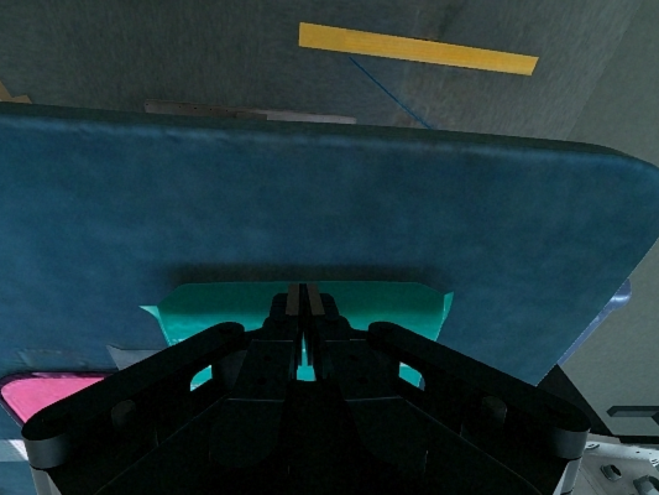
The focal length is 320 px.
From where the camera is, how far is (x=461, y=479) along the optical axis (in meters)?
0.060

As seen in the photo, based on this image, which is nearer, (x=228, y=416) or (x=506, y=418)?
(x=228, y=416)

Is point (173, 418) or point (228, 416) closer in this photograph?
point (228, 416)

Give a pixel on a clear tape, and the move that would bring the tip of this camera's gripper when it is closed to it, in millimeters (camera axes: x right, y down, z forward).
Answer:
(6, 446), offset (-347, 192, 172)

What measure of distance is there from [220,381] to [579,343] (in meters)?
1.126

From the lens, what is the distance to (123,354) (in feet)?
0.833

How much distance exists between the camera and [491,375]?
8.9 cm

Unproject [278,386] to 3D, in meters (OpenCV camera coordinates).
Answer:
(-0.012, 0.032, 0.072)

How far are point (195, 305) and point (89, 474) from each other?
0.430ft

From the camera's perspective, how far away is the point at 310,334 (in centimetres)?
12.2

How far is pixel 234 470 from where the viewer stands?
0.161ft

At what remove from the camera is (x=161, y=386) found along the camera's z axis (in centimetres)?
7.9

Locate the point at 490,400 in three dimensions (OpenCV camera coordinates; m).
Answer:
(0.038, 0.036, 0.080)

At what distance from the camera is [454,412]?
90 mm

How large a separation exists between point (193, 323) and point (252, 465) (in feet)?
0.485

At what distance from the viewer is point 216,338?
3.89 inches

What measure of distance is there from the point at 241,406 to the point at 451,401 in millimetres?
59

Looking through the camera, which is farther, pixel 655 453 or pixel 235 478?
pixel 655 453
